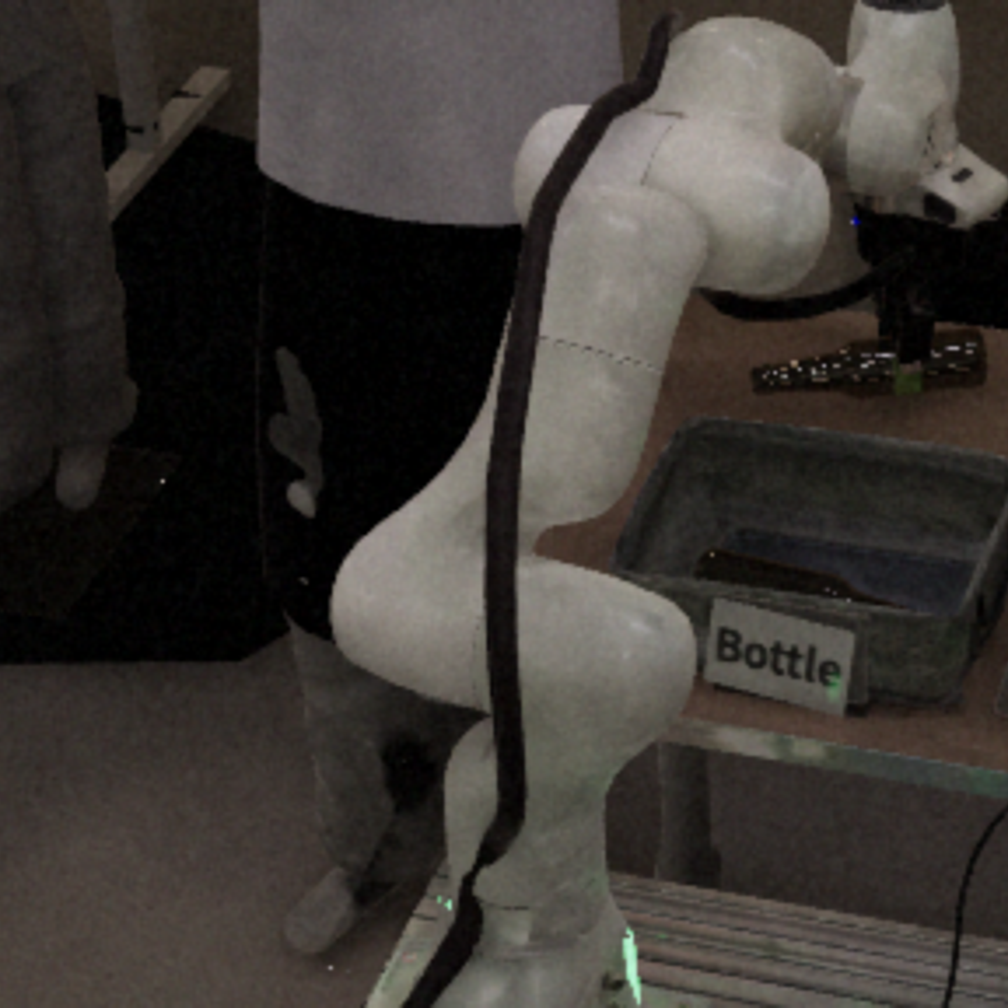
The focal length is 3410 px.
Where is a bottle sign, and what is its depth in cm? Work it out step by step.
Position in the image: (817, 652)
Opposite edges: (707, 641), (867, 668)
Size in pixels = √((867 - 707)² + (668 - 641)²) = 162 px
True size ≈ 12.4 cm
Distance = focal length × true size / size in pixels = 3410 × 12.4 / 162 = 261.0 cm
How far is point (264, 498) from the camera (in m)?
3.478
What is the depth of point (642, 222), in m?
2.238
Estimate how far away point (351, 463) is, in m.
3.332
